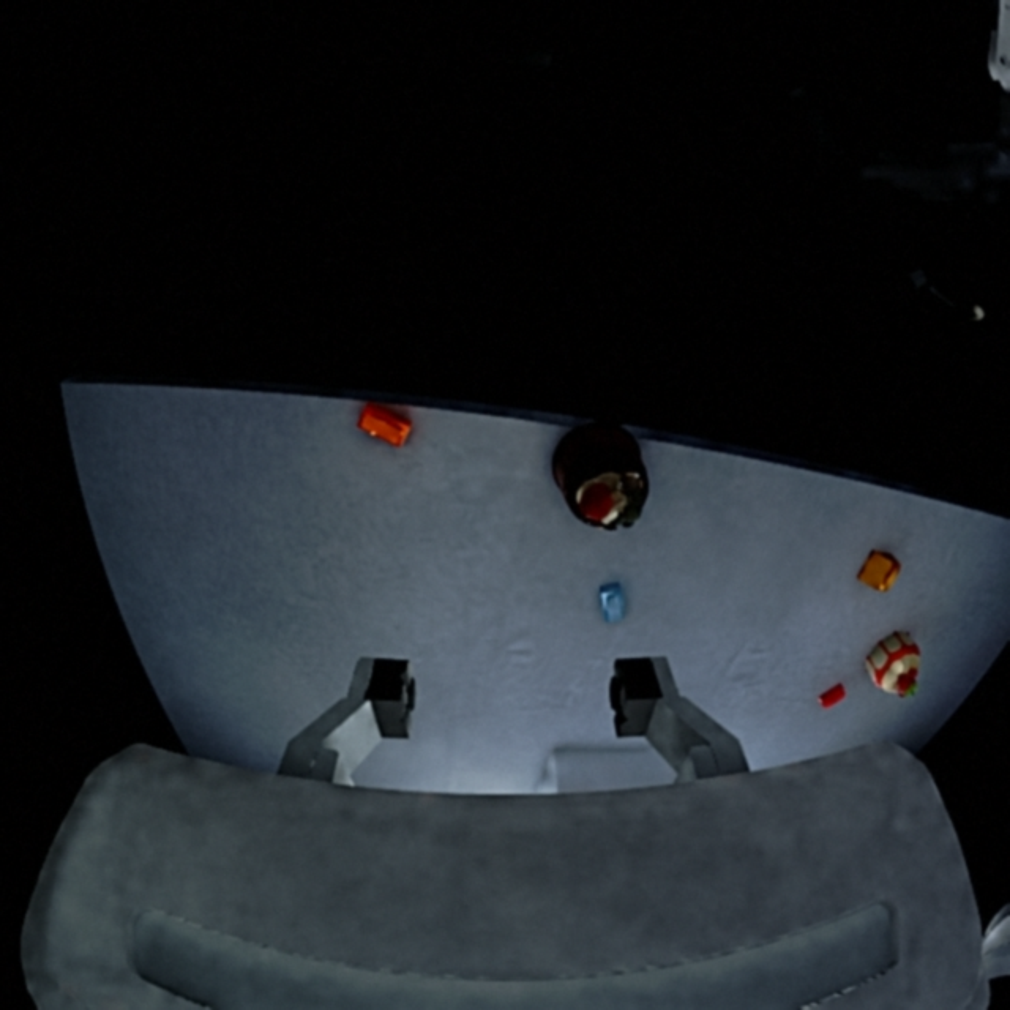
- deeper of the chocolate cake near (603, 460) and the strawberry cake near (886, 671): strawberry cake
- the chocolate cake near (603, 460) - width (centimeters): 5.3
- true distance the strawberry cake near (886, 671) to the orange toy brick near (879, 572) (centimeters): 15.2
